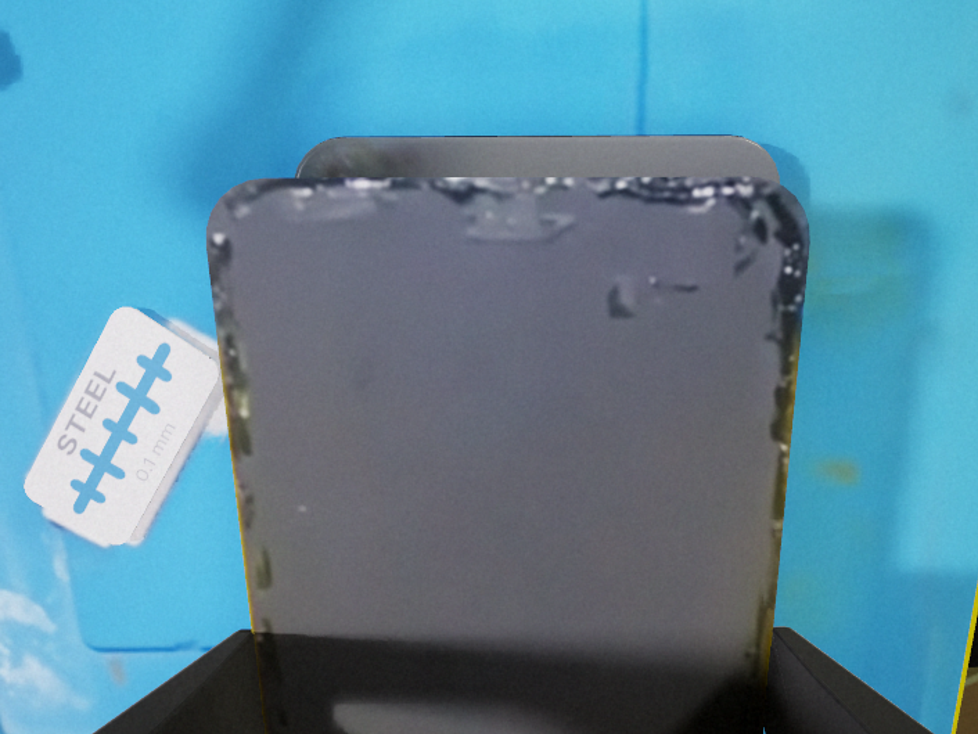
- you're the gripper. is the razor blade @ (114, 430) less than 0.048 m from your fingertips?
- No
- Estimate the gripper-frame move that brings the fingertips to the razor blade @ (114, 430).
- 0.069 m to the left; 0.023 m up; 0.031 m forward
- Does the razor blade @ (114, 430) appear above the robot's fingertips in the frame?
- Yes
